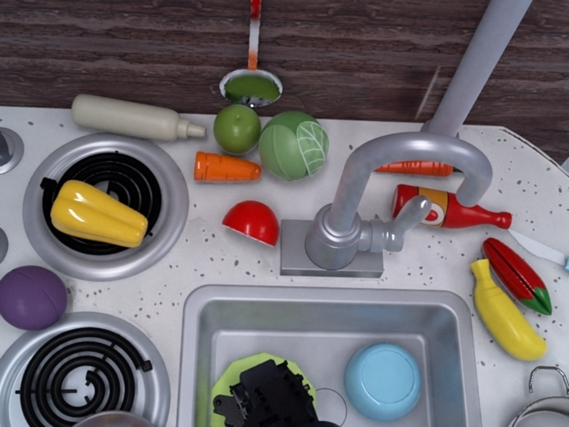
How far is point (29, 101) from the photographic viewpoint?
725 millimetres

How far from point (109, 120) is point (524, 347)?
1.402ft

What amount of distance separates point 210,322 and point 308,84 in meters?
0.241

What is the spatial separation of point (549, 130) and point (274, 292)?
1.130 ft

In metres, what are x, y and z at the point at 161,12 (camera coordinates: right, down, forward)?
(-0.100, -0.164, 0.601)

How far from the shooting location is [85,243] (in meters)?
0.673

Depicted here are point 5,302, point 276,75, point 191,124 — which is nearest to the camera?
point 5,302

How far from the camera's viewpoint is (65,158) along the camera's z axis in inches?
27.62

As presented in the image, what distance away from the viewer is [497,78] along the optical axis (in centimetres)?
68.5

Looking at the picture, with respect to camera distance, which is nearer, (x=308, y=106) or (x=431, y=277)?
(x=431, y=277)

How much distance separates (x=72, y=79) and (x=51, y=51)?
1.75 inches

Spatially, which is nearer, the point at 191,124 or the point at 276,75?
the point at 276,75

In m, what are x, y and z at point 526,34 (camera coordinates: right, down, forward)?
(0.205, -0.152, 0.626)

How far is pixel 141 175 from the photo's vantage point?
0.705m

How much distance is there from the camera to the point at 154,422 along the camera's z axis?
0.609 meters

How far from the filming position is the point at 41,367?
626 millimetres

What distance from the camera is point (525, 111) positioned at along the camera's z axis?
0.739 m
